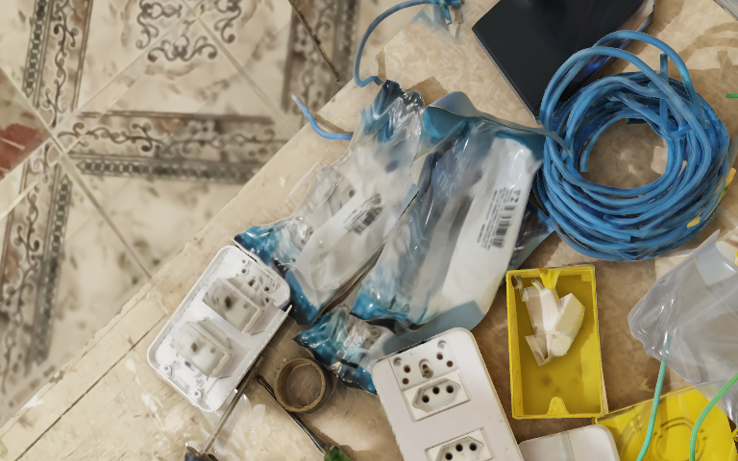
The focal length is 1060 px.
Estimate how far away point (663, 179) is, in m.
0.760
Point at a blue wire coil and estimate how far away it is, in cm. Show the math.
Pixel: (664, 103)
Edge pixels: (561, 65), (687, 241)
Size in pixels = √((687 - 561)² + (241 - 65)²) = 216 px
Physical size ≈ 15.6 cm
Distance = focal length × physical size / size in pixels = 1060 × 15.6 / 216 = 76.6 cm
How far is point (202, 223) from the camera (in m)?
1.704
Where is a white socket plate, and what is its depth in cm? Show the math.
Pixel: (196, 354)
Edge pixels: (175, 390), (264, 268)
Size in pixels = √((264 - 175)² + (390 - 268)²) = 151 px
Physical size ≈ 12.1 cm
Distance = focal length × physical size / size in pixels = 1060 × 12.1 / 151 = 84.9 cm
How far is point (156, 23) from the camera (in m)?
1.786
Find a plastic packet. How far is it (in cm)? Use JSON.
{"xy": [371, 174], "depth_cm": 83.5}
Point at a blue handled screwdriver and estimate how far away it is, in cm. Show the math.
Pixel: (221, 422)
Edge pixels: (214, 435), (264, 354)
Size in pixels = √((264 - 214)² + (435 - 354)²) = 95 px
Physical size ≈ 7.5 cm
Distance = focal length × physical size / size in pixels = 1060 × 7.5 / 95 = 83.7 cm
